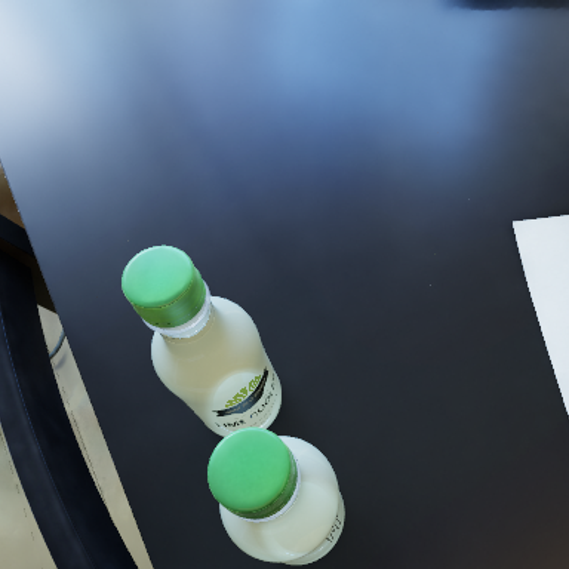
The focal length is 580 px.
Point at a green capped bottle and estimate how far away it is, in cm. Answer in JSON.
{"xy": [205, 375], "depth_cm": 24.4}
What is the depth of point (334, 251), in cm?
39.5
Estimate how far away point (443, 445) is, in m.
0.337
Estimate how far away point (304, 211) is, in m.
0.409
